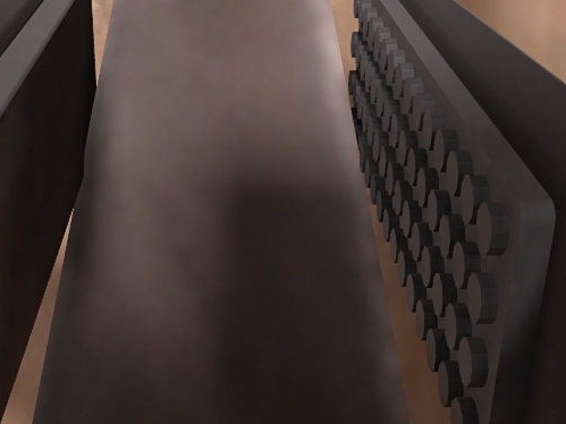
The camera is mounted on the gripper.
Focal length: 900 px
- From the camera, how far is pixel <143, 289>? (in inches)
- 3.8 inches or so.
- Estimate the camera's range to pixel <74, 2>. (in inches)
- About 3.6 inches.
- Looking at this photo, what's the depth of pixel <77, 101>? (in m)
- It's about 0.095 metres away.
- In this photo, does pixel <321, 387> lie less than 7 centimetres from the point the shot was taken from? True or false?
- False
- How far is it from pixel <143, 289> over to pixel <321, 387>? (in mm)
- It's about 22 millimetres.
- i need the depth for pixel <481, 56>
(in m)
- Roughly 0.074 metres from the viewpoint.
